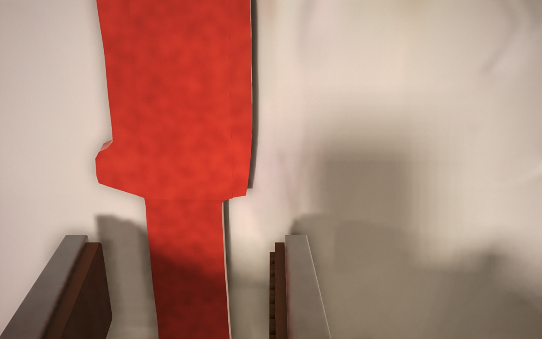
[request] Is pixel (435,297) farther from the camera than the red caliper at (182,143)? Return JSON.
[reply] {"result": true}
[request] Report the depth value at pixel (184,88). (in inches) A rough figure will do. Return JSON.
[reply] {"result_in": 5}
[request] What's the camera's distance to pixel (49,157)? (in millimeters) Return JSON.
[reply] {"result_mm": 136}
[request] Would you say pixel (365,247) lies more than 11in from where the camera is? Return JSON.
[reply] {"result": false}
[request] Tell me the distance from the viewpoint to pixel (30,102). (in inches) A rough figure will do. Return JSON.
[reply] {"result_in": 5}
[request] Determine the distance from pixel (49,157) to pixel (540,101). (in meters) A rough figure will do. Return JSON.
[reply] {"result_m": 0.10}
